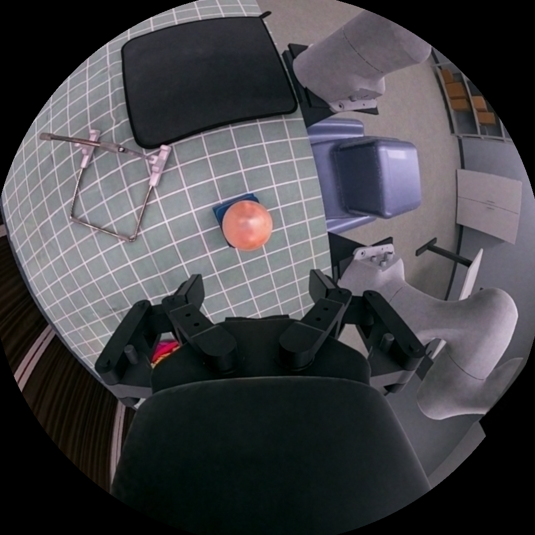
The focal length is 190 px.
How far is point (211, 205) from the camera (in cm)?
28.6
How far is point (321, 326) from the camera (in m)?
0.070
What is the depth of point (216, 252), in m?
0.317
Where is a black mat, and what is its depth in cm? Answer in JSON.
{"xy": [185, 80], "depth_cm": 18.0}
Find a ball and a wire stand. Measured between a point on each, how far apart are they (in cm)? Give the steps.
Ball: pixel (243, 228), depth ≈ 20.1 cm
Wire stand: pixel (90, 144), depth ≈ 8.8 cm
Offset in the image plane ≈ 14.3 cm
Depth offset = 20.1 - 8.8 = 11.3 cm
Straight-line distance = sqrt(offset in the image plane^2 + depth offset^2) = sqrt(14.3^2 + 11.3^2) = 18.2 cm
